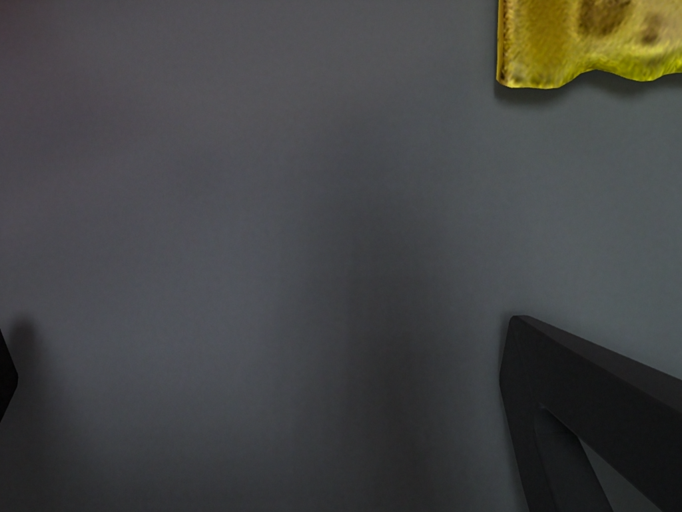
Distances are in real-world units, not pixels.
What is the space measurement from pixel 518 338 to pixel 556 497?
0.072 ft

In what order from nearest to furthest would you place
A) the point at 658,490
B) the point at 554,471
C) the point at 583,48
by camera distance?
the point at 658,490 < the point at 554,471 < the point at 583,48

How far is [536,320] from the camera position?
0.245 feet

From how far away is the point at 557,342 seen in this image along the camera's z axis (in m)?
0.063

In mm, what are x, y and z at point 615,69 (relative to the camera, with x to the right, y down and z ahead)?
(48, -33, 87)

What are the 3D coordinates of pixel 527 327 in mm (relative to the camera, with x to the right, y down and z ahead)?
(27, 10, 72)

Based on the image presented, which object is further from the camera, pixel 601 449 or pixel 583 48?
pixel 583 48

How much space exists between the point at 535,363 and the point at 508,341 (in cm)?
1.1

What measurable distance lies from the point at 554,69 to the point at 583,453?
6.2 centimetres

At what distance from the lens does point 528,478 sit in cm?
7.2

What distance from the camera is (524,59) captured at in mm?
86

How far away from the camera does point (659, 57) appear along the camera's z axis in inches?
3.38

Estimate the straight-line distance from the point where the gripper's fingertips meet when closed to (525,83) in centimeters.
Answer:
6.4

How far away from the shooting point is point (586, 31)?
8.6cm

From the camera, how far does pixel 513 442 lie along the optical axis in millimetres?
78

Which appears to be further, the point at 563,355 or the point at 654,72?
the point at 654,72

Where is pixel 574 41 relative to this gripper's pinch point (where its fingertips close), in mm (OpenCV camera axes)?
(55, -53, 3)

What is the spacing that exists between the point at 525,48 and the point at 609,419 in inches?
2.49

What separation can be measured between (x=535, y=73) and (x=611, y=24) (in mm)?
16

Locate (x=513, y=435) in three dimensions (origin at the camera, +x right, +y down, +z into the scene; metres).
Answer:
(0.027, 0.028, 0.078)

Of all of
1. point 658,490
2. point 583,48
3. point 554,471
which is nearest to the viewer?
point 658,490

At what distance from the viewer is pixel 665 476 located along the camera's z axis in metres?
0.043

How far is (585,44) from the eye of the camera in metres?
0.087

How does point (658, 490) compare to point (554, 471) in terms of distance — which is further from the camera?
point (554, 471)

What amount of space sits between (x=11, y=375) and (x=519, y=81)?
0.100 metres

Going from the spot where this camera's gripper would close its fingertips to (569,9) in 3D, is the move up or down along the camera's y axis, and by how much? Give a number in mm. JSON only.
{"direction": "up", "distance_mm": 58}
